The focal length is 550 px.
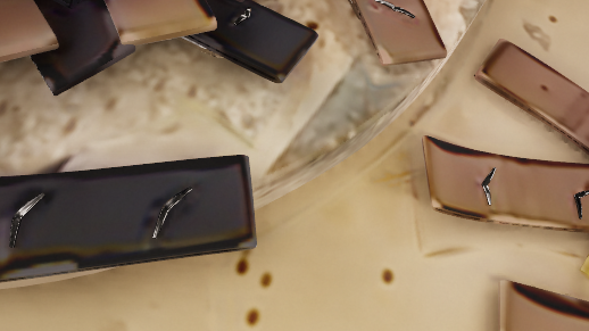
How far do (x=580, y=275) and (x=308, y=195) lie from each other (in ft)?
0.246

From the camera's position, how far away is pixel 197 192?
11.2cm

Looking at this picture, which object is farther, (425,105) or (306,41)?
(425,105)

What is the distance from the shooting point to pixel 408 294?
5.28 inches

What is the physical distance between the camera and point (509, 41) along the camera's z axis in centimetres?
18.1

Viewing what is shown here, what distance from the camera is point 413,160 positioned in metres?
0.153

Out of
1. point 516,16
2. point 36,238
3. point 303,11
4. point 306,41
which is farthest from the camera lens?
point 516,16

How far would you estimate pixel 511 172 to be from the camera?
149 mm

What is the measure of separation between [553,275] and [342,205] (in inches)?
2.29

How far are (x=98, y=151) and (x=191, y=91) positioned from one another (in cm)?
2.6

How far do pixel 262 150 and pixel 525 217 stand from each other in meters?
0.072

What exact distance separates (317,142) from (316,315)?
0.041m

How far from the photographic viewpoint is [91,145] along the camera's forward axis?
0.123 meters

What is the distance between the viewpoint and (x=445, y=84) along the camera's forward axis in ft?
0.550

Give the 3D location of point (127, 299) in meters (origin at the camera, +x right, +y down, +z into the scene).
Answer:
(-0.037, 0.030, 0.124)

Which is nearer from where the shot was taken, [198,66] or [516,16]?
[198,66]

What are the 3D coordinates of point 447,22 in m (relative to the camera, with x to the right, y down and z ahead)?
(0.044, -0.042, 0.159)

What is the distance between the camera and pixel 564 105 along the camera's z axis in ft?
0.540

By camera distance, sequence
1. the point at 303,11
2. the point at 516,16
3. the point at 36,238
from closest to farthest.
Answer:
the point at 36,238
the point at 303,11
the point at 516,16

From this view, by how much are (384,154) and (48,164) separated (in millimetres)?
84

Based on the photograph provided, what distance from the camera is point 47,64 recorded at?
11.0 centimetres

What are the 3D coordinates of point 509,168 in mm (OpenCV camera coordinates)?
(59, 1, 150)

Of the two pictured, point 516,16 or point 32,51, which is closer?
point 32,51
